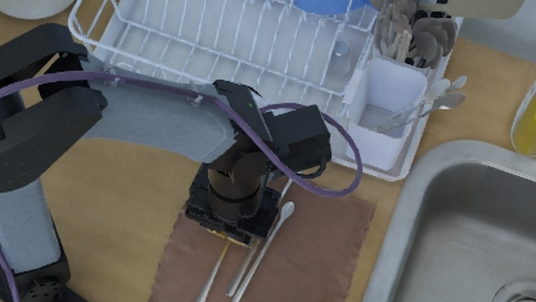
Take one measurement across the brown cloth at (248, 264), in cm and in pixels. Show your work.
Real size ≈ 22.5 cm
Opposite edges: (168, 239), (348, 296)
Size in pixels = √((348 − 168)² + (296 − 239)²) = 189 px
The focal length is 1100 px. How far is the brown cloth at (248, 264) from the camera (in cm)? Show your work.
Depth = focal length × real size ÷ size in pixels = 1100 × 22.5 ÷ 189 = 131.0 cm
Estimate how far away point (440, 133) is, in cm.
139.9
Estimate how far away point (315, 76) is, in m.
1.407
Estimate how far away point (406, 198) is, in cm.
135.8
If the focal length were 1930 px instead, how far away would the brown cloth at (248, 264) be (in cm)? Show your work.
Depth = focal length × real size ÷ size in pixels = 1930 × 22.5 ÷ 189 = 229.8 cm
